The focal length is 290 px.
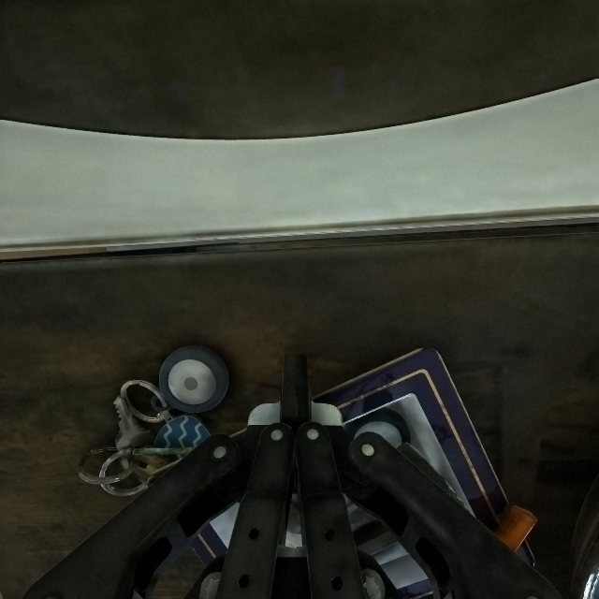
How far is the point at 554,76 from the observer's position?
278mm

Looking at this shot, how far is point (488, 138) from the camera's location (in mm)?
18

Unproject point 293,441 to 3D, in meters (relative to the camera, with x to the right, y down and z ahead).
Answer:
(-0.002, 0.049, 0.100)

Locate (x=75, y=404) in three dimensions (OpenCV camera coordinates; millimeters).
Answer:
(-135, 63, 176)

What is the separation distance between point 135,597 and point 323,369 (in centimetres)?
11.2

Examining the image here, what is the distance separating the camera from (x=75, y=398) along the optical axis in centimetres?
17.5

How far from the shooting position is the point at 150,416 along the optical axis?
0.576 ft

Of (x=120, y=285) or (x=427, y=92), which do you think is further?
(x=427, y=92)

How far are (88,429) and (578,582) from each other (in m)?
0.265

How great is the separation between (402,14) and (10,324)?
304 millimetres

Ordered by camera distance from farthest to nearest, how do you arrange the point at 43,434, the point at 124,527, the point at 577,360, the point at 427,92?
the point at 427,92
the point at 43,434
the point at 577,360
the point at 124,527

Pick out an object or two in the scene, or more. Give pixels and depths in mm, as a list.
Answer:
- round keyholder (192, 387): 156 mm
- keys (143, 463): 180 mm

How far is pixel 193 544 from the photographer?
161 millimetres

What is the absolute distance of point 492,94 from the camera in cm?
30.8

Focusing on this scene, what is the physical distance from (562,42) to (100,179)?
35.4cm

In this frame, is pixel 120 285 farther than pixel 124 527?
Yes

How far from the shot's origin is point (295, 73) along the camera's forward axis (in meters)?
0.247

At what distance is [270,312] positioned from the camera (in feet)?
0.521
